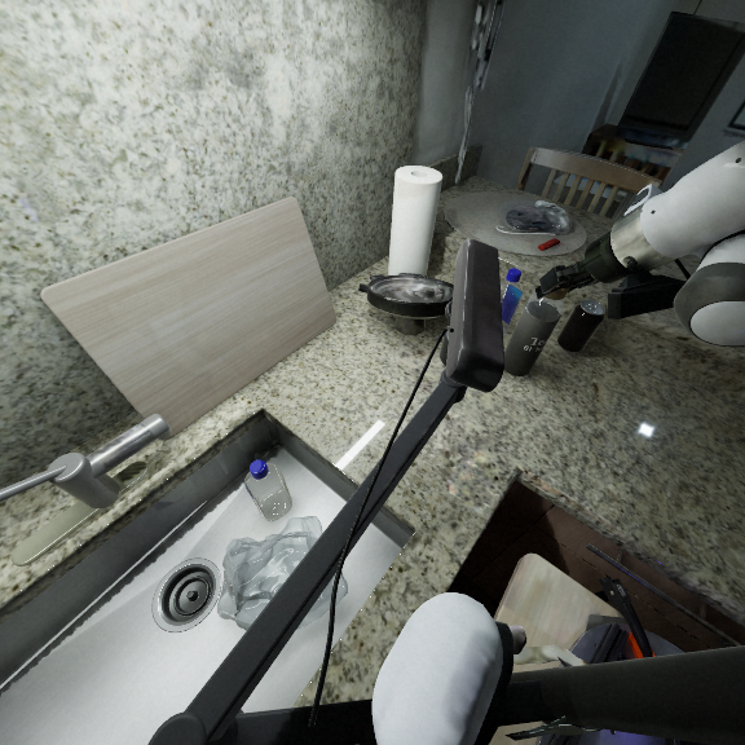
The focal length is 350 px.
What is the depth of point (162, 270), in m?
0.57
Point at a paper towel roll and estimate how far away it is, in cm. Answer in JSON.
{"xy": [414, 246], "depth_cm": 91.8}
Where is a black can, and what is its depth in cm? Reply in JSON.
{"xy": [590, 317], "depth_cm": 78.4}
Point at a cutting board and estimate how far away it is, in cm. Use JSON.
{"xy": [141, 330], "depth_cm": 56.7}
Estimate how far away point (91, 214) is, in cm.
47.6
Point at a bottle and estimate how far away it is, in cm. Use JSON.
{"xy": [525, 353], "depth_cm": 74.3}
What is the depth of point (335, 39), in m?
0.63
